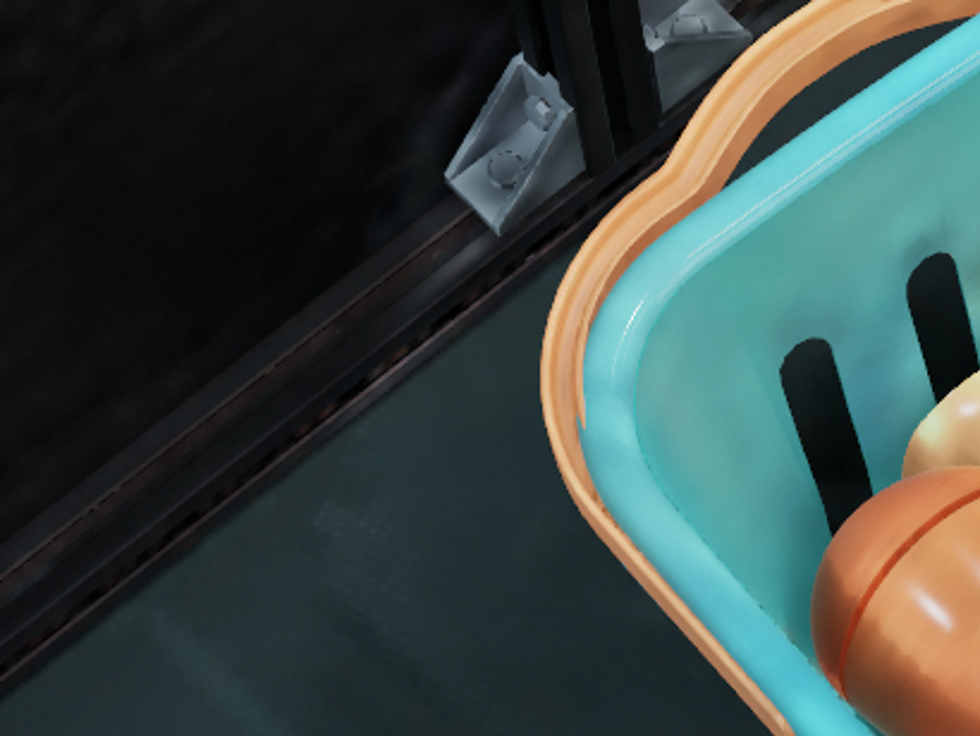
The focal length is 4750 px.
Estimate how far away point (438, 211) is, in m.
1.046
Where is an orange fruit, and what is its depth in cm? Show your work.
Position in the image: (873, 529)
Opposite edges: (816, 657), (957, 466)
Size in the image = √((957 - 816)² + (657 - 466)²) = 237 px
True size ≈ 4.8 cm
Distance from the camera = focal length · true size / size in the image = 4750 · 4.8 / 237 = 96.2 cm
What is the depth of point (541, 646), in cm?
102.0
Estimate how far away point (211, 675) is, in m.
1.022
